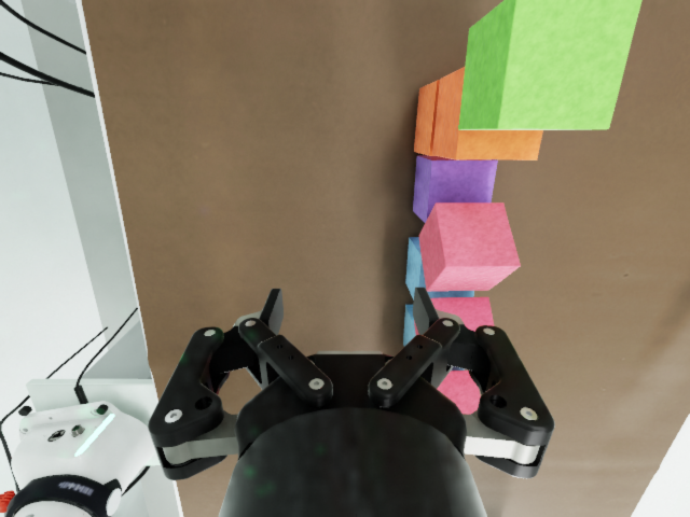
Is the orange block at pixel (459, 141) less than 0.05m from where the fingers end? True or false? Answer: False.
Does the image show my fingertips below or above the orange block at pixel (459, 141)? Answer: Below.
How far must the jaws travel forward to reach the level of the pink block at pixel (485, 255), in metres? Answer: Roughly 0.052m.
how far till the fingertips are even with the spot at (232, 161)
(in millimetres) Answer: Roughly 174mm.
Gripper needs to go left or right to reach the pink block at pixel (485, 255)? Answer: Right.
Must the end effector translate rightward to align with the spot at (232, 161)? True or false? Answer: False.
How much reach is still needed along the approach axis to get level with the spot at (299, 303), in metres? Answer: Roughly 0.168m.
